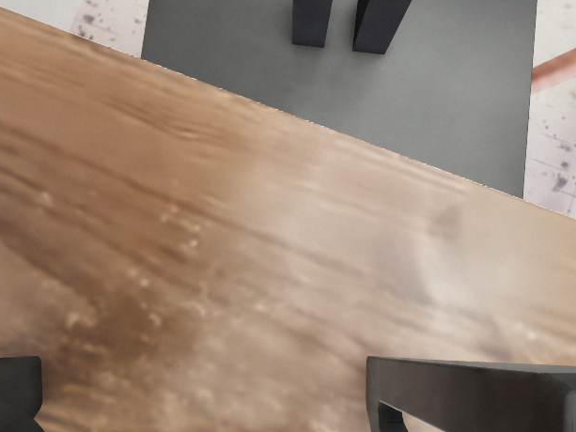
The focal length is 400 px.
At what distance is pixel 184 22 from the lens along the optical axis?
0.617 m

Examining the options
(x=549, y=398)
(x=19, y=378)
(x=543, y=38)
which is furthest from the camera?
(x=543, y=38)

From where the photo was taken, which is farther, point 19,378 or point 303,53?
point 303,53

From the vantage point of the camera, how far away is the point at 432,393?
6.3 centimetres

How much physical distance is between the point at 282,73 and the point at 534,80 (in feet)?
1.562

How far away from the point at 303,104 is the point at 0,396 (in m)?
0.564

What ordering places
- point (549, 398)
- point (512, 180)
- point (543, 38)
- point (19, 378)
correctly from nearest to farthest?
point (549, 398) < point (19, 378) < point (512, 180) < point (543, 38)

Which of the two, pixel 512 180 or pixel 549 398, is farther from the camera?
pixel 512 180

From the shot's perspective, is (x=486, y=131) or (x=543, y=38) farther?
(x=543, y=38)

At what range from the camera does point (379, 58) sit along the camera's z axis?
0.613 m

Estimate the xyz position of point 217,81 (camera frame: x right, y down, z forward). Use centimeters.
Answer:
(-10.8, -20.7, 61.0)

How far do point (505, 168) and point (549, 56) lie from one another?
458mm

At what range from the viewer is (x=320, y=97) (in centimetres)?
60.8

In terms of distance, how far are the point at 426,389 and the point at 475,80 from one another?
65.1 centimetres

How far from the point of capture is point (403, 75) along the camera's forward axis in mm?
611

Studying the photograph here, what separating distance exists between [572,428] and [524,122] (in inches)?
26.84

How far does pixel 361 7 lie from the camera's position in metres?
0.561

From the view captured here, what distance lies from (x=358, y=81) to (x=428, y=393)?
23.66 inches

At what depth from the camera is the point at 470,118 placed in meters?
0.606

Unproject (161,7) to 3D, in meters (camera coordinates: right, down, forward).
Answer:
(-0.198, -0.325, 0.619)

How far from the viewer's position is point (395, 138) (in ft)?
1.980

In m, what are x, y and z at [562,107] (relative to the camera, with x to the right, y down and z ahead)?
(0.597, -0.236, 0.861)

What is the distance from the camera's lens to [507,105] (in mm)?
607
